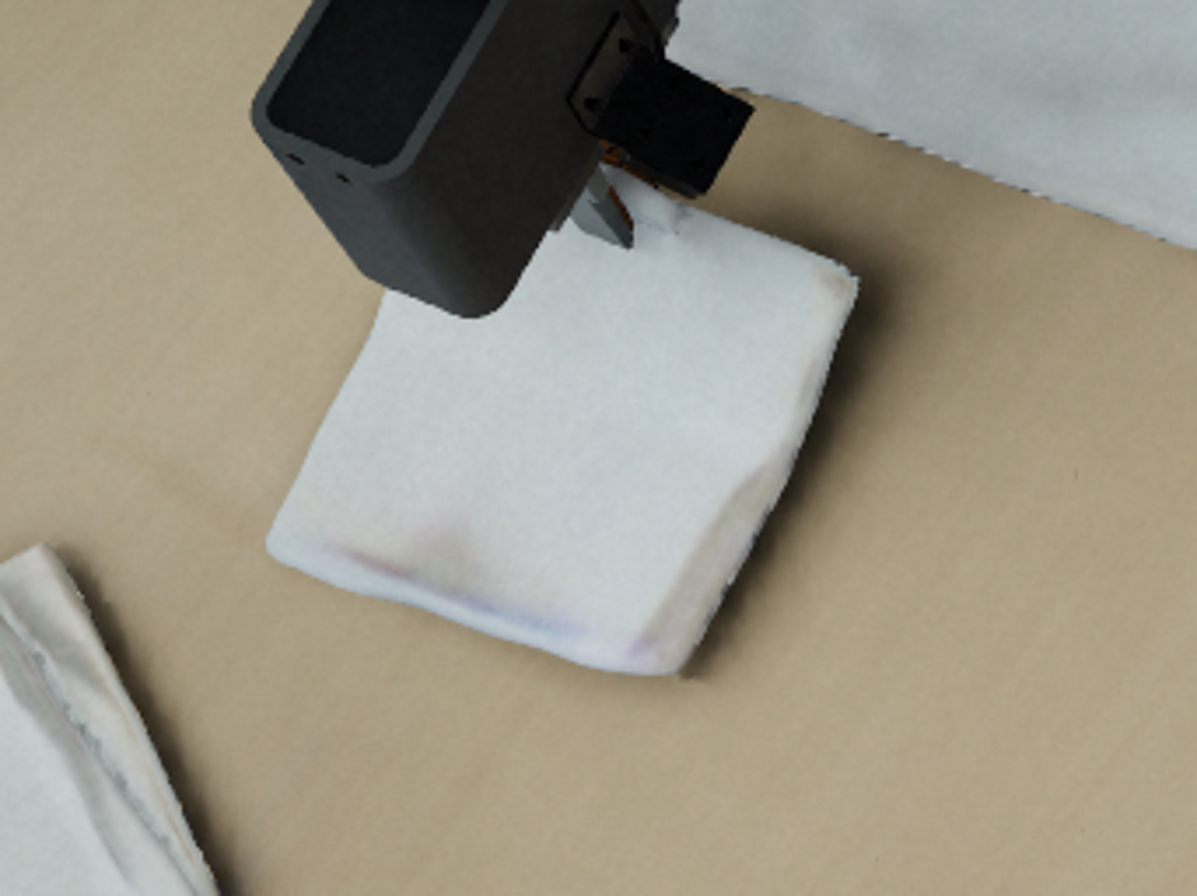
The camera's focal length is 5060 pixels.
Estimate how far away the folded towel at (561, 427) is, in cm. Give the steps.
Real size: about 13.2 cm
Endpoints: (475, 629), (663, 192)
Size in the image = sqrt((663 - 475)^2 + (629 - 192)^2) = 476 px
Depth = focal length * real size / size in the image = 5060 * 13.2 / 476 = 140.3 cm
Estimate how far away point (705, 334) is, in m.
1.378
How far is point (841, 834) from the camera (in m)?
1.348
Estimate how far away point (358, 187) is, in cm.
122.6
